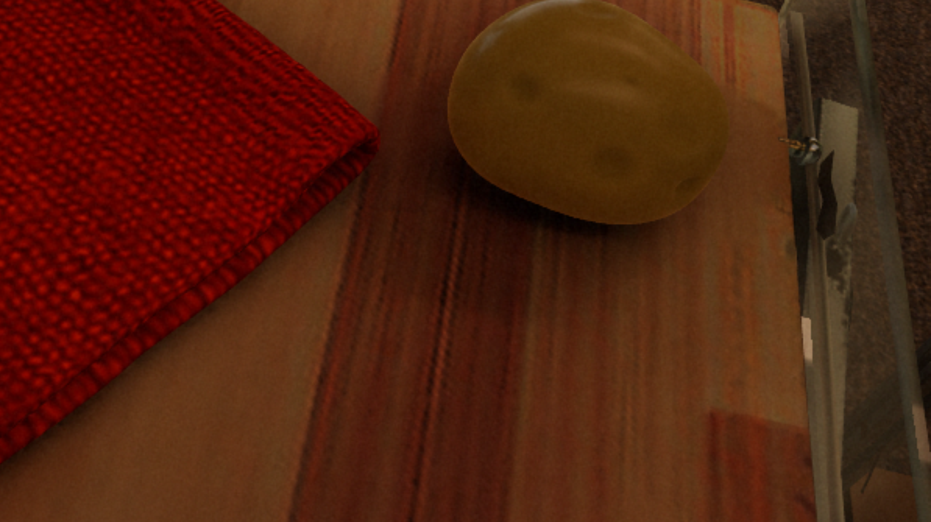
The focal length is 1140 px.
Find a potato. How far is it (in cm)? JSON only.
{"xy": [599, 72], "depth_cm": 16.9}
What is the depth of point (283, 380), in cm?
16.8
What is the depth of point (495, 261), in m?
0.187
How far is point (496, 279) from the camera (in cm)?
18.5
